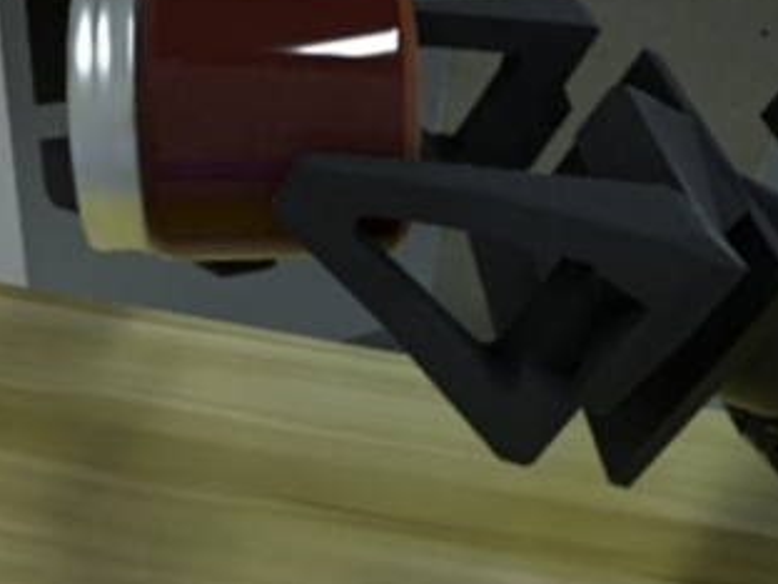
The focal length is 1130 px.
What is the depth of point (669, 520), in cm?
58.9
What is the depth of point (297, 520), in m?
0.56
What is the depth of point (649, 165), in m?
0.25
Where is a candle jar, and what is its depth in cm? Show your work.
Pixel: (317, 86)
Edge pixels: (135, 108), (421, 108)
Span in pixels = 421 - 135 = 286 px
Real span ~ 5.2 cm
Depth = focal length * real span / span in pixels = 1130 * 5.2 / 286 = 20.5 cm
